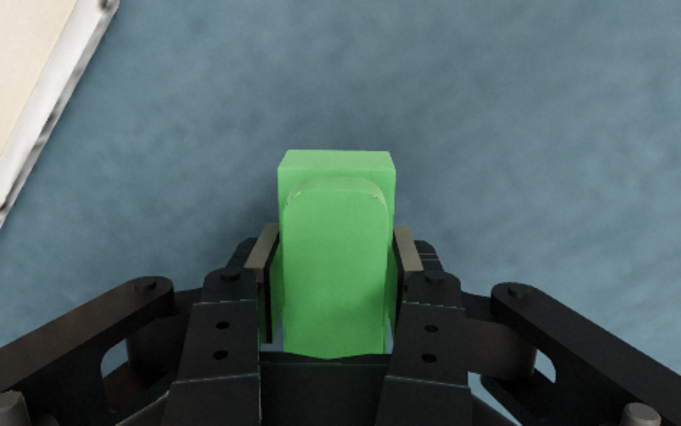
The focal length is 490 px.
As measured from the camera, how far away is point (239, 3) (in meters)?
0.21

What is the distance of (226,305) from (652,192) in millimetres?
223

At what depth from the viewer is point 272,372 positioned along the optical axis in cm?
8.4

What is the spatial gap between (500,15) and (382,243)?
5.47 inches

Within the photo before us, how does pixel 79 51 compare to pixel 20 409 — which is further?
pixel 79 51

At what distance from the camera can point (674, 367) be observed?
0.26 m

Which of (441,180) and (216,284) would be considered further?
(441,180)

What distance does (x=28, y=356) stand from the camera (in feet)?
0.28

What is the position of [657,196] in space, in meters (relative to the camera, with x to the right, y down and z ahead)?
(0.152, -0.008, 0.235)

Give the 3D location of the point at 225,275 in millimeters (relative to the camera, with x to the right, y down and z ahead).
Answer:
(-27, 15, 114)

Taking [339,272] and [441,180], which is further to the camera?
[441,180]

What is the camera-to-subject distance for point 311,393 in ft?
0.26

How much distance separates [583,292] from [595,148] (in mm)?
75

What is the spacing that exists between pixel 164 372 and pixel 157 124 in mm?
149

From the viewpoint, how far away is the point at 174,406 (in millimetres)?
63

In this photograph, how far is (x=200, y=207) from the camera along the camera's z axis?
243 millimetres

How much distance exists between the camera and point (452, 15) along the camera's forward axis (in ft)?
0.70
